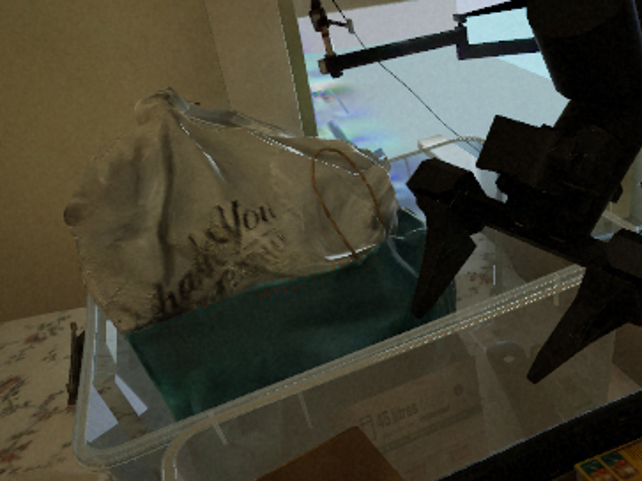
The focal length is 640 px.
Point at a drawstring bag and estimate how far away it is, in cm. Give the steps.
Pixel: (144, 232)
Edge pixels: (74, 238), (348, 142)
Size in the image = √((348 - 74)² + (238 - 142)²) = 290 px
Physical size ≈ 28.6 cm
Distance = focal length × physical size / size in the image = 640 × 28.6 / 290 = 63.1 cm
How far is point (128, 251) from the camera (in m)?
0.604
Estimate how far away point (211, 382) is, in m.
0.650
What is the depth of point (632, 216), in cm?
184.6
